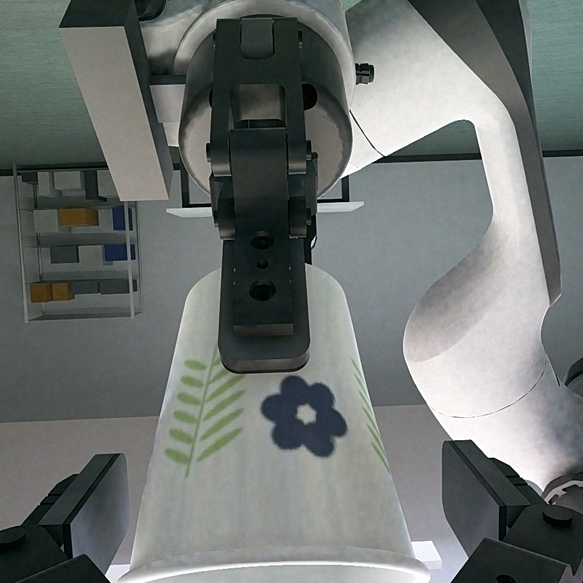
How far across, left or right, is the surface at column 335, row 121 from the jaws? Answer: right 21 mm
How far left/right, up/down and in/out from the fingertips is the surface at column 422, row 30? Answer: right 80 mm, up 180 mm and forward 171 mm
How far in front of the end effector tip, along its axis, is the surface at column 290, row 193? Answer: about 8 mm
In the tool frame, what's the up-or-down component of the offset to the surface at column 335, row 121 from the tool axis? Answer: up 111 mm
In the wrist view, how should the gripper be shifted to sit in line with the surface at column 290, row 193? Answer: right 1 mm and up 77 mm
